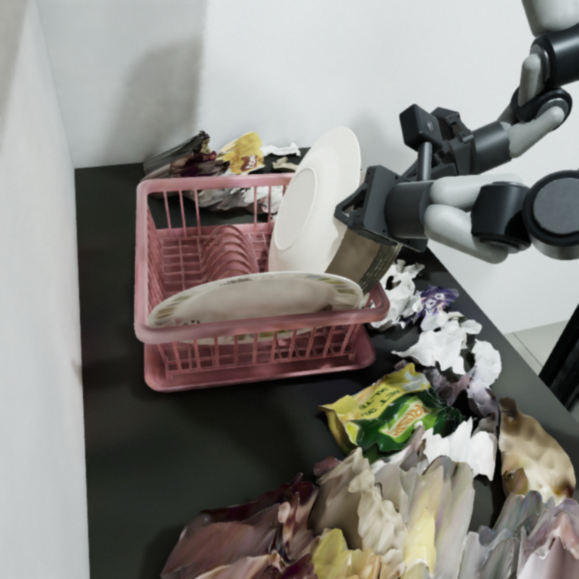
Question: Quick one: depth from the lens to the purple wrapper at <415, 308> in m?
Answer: 0.754

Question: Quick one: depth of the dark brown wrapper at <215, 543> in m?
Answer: 0.494

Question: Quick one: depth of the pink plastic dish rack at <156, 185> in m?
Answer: 0.853

